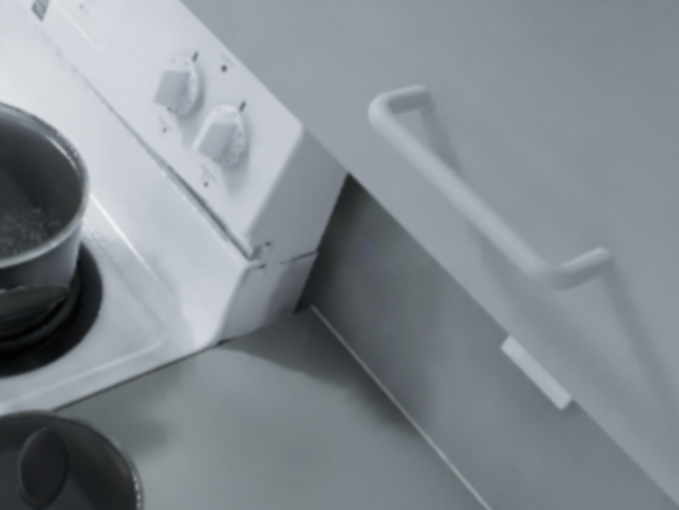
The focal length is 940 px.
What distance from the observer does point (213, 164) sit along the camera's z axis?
0.834 metres

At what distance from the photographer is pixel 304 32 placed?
0.411 meters

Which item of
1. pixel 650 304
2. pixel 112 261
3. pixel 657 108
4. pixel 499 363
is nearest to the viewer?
pixel 657 108

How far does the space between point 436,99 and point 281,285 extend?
22.56 inches

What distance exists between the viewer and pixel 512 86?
338 mm

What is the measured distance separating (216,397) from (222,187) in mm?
202

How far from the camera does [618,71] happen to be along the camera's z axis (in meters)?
0.306

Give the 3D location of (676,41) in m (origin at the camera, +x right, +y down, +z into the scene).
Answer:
(0.100, -0.064, 0.290)

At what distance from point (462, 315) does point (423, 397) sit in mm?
112

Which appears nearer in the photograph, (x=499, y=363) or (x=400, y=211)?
(x=400, y=211)

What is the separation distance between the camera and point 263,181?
0.796m

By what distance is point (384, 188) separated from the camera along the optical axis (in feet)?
1.315

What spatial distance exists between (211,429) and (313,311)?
199mm

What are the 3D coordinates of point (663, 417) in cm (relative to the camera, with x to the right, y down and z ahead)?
(11.1, 5.6, 32.9)

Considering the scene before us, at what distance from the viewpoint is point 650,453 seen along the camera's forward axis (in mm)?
337

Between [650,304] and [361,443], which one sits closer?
[650,304]

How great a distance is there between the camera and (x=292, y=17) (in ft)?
1.358
